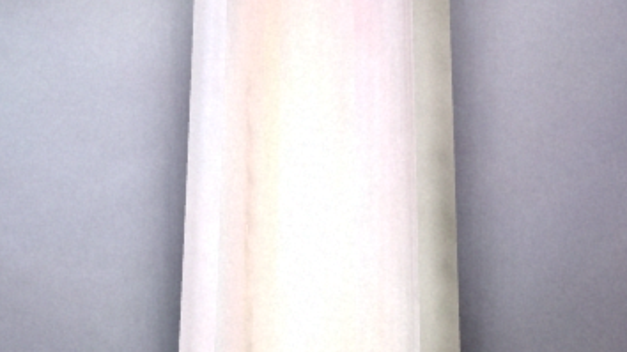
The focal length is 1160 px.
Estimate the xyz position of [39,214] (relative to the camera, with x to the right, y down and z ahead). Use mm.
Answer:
(-34, 5, 145)

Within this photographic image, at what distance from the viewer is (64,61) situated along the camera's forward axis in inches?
5.92

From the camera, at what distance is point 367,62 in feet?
0.46

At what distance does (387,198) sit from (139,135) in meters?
0.04

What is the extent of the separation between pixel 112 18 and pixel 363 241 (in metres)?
0.05

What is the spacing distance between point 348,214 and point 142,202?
27 millimetres

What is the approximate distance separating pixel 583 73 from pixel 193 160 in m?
0.05

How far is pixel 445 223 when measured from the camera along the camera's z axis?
0.12 m

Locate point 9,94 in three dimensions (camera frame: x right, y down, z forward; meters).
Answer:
(-0.039, -0.010, 0.149)

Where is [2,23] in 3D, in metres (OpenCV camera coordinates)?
(-0.040, -0.020, 0.152)

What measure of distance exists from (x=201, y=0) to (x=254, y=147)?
18 mm

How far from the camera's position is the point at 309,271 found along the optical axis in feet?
0.45

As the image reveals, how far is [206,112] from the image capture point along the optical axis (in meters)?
0.13

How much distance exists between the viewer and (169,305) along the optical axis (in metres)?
0.14

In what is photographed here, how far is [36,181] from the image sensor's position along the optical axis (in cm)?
14.6

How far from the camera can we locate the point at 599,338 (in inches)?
5.49

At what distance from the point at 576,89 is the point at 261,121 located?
41 mm

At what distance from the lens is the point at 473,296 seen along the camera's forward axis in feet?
0.46
